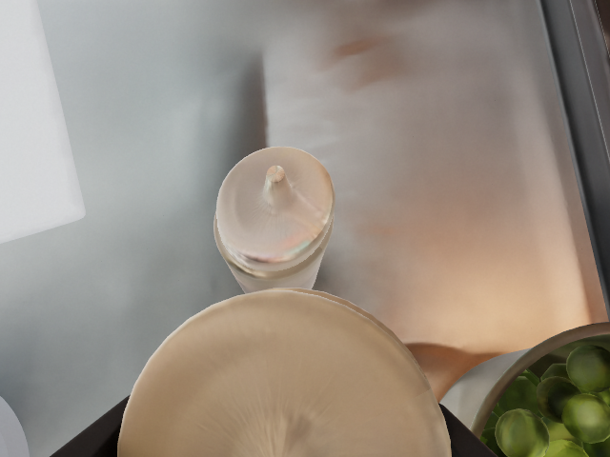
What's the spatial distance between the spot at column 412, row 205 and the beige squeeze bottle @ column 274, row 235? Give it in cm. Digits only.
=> 19.3
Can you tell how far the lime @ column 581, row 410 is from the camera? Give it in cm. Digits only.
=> 26.3
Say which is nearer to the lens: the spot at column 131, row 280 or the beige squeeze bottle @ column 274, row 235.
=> beige squeeze bottle @ column 274, row 235
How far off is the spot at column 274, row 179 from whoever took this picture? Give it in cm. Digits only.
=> 17.9
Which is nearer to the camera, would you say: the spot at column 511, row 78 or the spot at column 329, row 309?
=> spot at column 329, row 309
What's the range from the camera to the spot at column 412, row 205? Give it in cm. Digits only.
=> 37.3
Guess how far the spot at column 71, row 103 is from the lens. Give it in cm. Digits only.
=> 38.4
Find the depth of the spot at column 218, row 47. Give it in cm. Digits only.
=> 39.9
